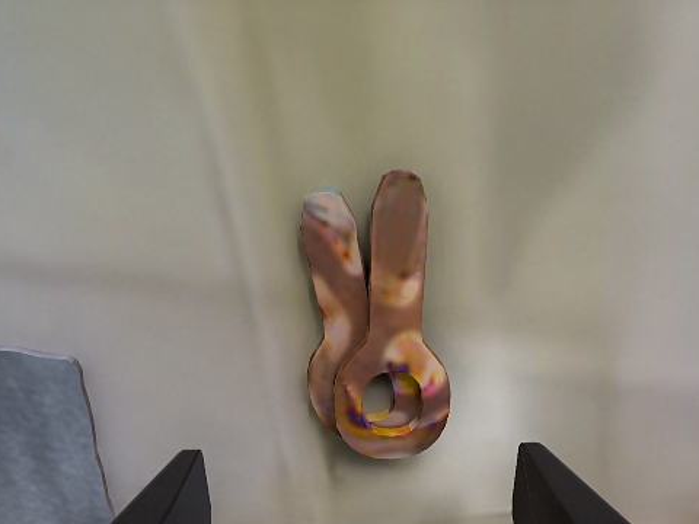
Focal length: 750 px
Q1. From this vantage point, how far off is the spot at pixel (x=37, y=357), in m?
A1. 0.134

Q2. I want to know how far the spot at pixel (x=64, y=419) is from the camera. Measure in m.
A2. 0.141

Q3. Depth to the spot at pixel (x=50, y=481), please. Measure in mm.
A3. 150

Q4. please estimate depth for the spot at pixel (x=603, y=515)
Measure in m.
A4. 0.084

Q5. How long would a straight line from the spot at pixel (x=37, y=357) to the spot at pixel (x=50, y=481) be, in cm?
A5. 3.1

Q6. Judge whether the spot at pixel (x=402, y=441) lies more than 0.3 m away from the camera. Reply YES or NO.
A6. NO

